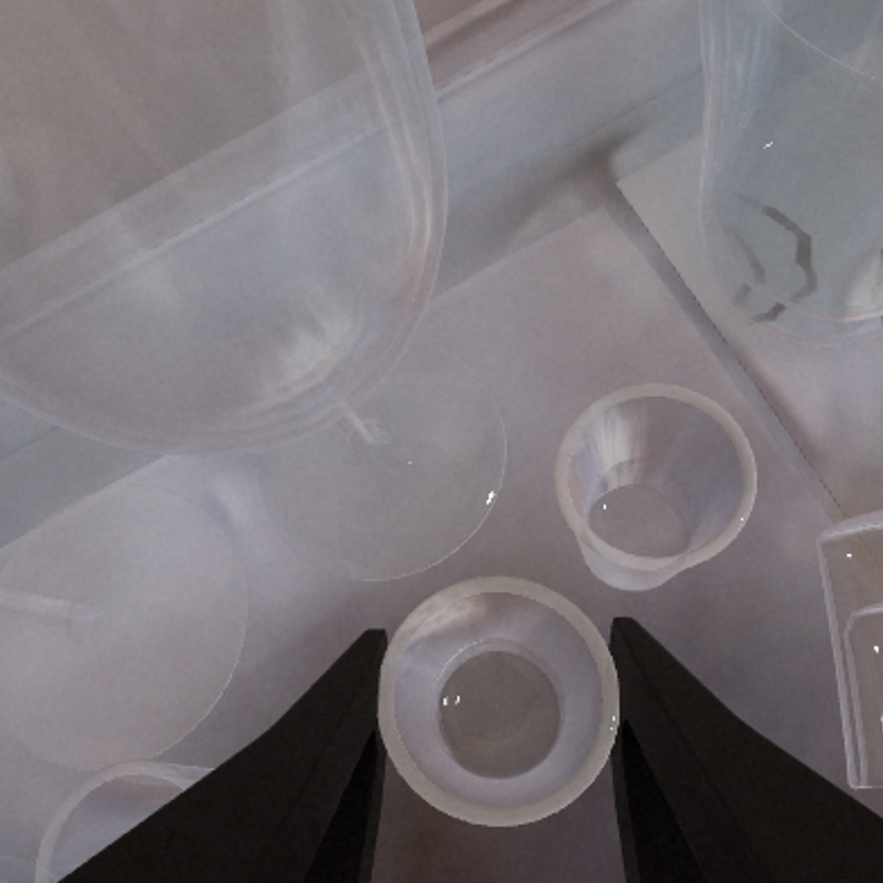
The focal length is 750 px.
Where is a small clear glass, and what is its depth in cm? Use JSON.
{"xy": [487, 685], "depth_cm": 13.8}
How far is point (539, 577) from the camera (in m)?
0.180
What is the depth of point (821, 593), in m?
0.170
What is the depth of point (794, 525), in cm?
17.5
